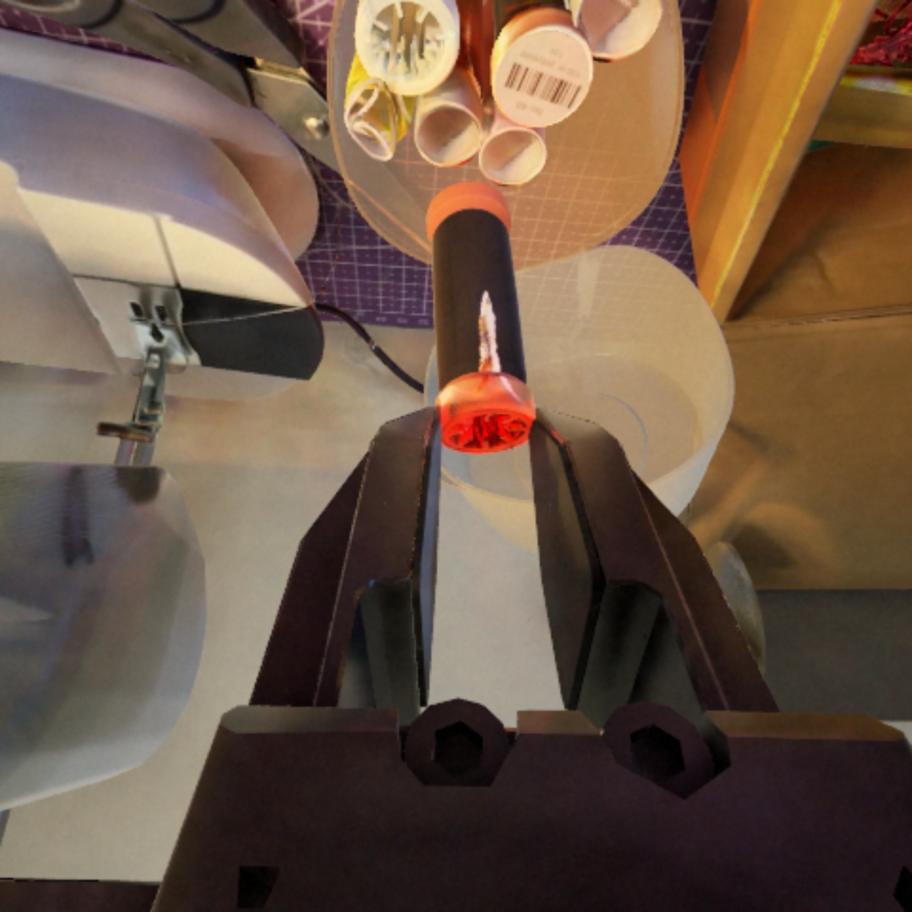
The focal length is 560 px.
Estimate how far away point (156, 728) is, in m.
0.149
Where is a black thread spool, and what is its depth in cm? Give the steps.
Position in the image: (466, 282)
Edges: (457, 184), (490, 451)
Apparent size = √((490 − 457)² + (451 − 184)²) = 269 px
Actual size ≈ 5.7 cm
Distance from the camera = focal length × actual size ÷ apparent size = 560 × 5.7 ÷ 269 = 11.9 cm
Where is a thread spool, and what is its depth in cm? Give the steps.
Position in the image: (559, 65)
Edges: (492, 63), (592, 63)
Apparent size = 592 − 492 = 100 px
Actual size ≈ 1.8 cm
Distance from the camera = focal length × actual size ÷ apparent size = 560 × 1.8 ÷ 100 = 10.1 cm
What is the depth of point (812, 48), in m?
0.097
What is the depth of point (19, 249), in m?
0.152
